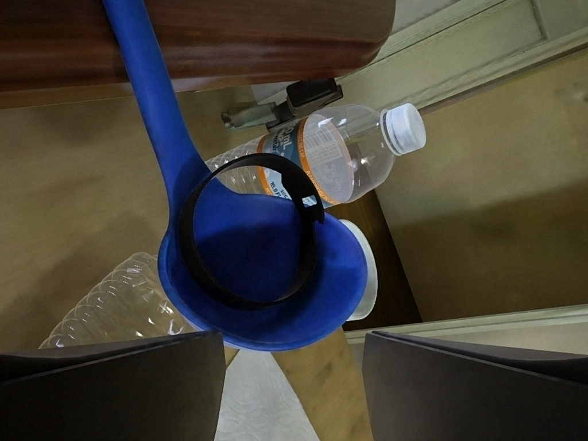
jaw alignment to the point at (303,420)	right 0.9 cm / down 31.1 cm
claw tip to the black band at (293,179) distance	10.7 cm
the point at (21,136) left-right relation to gripper	left
the point at (310,296) left-right offset from the jaws	right 0.7 cm
